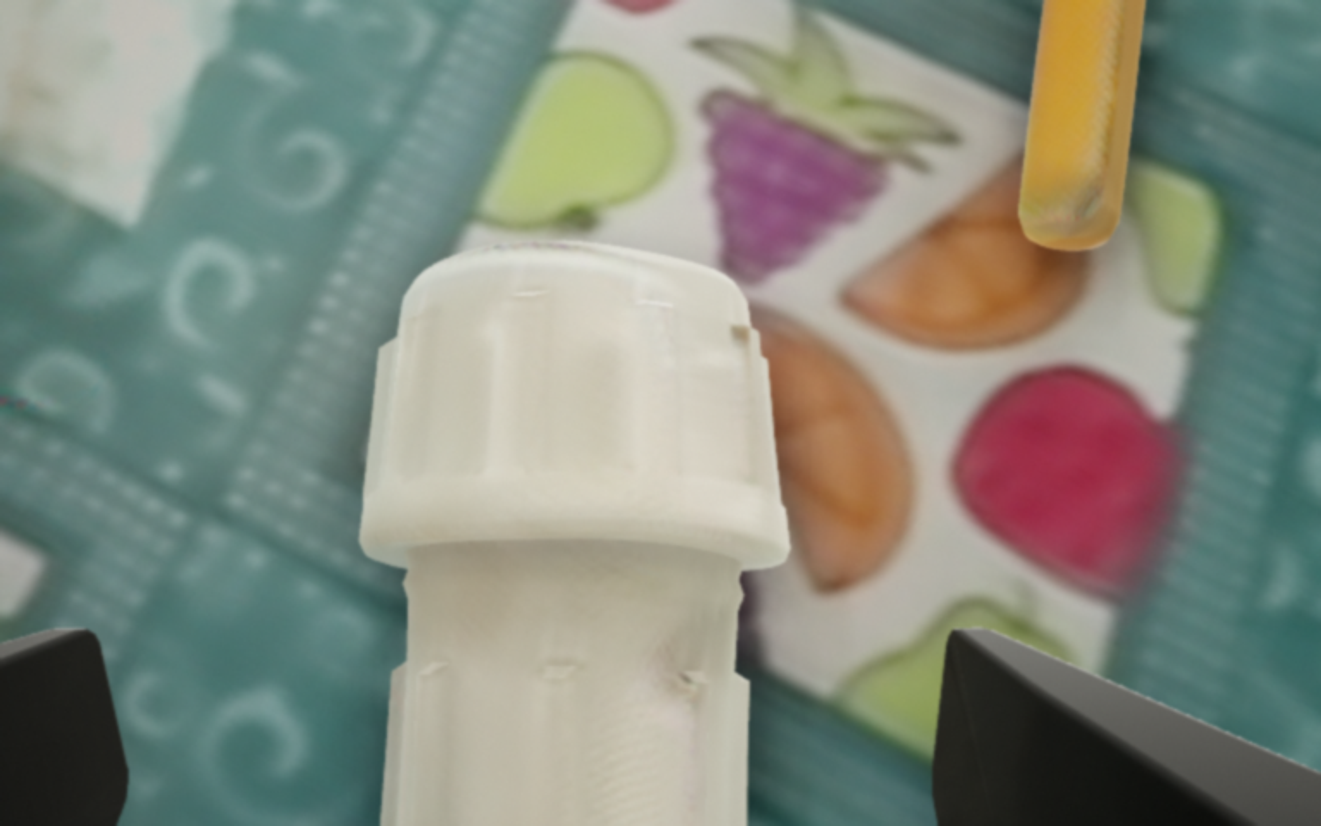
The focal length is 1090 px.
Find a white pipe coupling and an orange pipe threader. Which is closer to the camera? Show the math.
White pipe coupling: at (590, 388), depth ≈ 9.3 cm
Orange pipe threader: at (1099, 117), depth ≈ 11.9 cm
Comparison: 9.3 < 11.9
Answer: white pipe coupling
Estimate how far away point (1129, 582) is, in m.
0.128
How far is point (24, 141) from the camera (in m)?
0.139
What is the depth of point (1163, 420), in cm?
13.2
